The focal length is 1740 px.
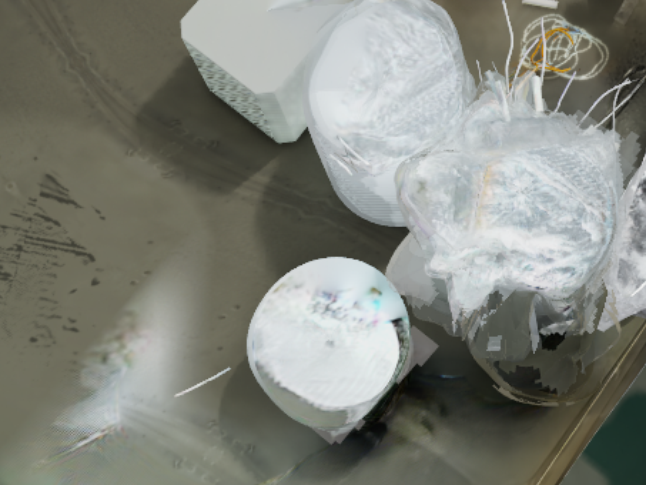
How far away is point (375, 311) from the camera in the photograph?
1541mm

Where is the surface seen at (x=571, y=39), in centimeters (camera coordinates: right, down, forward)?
(23.8, -19.5, 167.3)

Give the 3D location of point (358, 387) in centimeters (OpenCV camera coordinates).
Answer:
(3.1, 12.7, 152.7)

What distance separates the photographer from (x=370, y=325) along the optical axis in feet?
5.046

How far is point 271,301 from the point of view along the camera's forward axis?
155.3cm

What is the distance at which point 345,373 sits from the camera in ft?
5.014

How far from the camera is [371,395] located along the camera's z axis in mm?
1526

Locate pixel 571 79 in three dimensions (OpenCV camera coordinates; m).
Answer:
(0.227, -0.150, 1.598)

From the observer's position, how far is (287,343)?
154.1 centimetres

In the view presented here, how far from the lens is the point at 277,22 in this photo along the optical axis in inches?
62.51

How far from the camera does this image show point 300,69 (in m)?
1.584

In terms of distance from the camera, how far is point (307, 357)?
153.6cm
